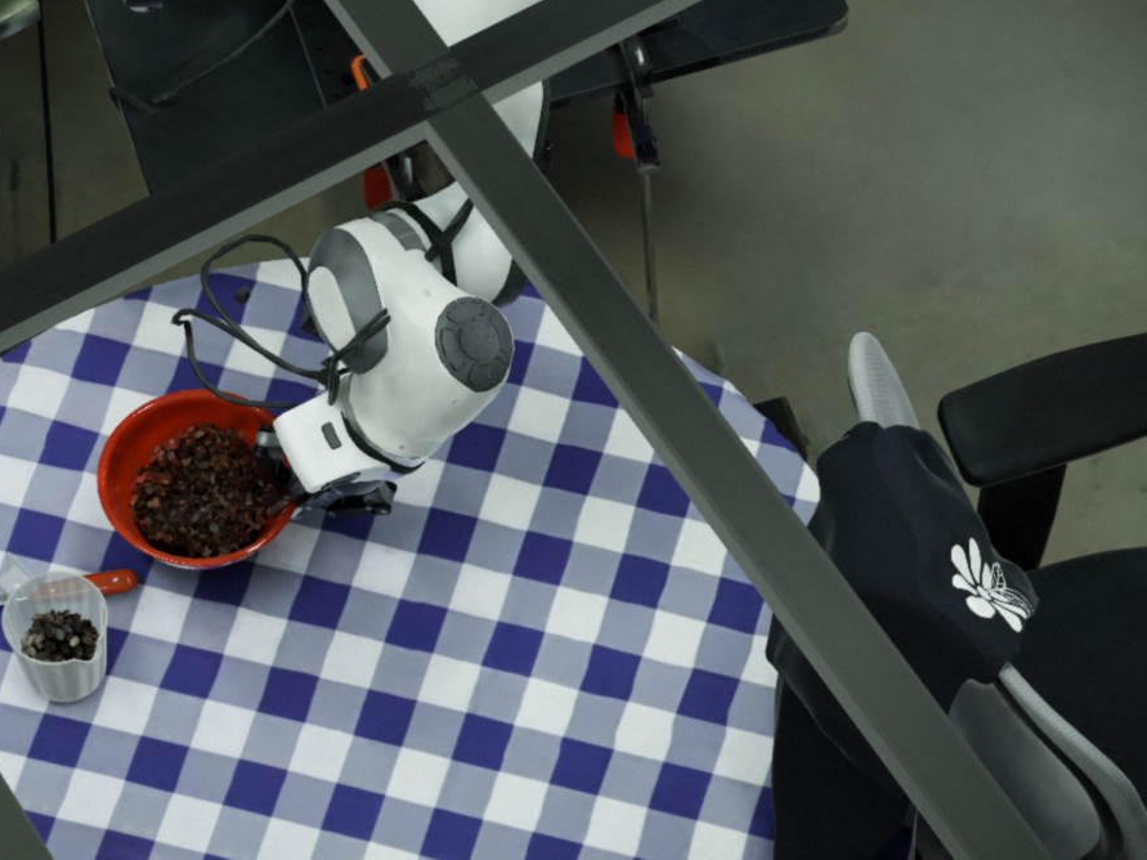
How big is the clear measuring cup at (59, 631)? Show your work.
True size ≈ 10.7 cm
Edge pixels: (40, 574), (81, 698)
Size in the image = √((81 − 40)² + (698 − 574)²) = 131 px
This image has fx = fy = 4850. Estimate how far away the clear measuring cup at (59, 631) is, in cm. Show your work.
Depth = focal length × true size / size in the image = 4850 × 10.7 / 131 = 396.1 cm
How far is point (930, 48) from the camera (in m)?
5.088
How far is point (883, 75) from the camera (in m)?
5.072
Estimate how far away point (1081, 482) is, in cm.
480.4
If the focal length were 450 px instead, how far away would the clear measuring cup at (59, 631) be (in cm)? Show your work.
Depth = focal length × true size / size in the image = 450 × 10.7 / 131 = 36.8 cm
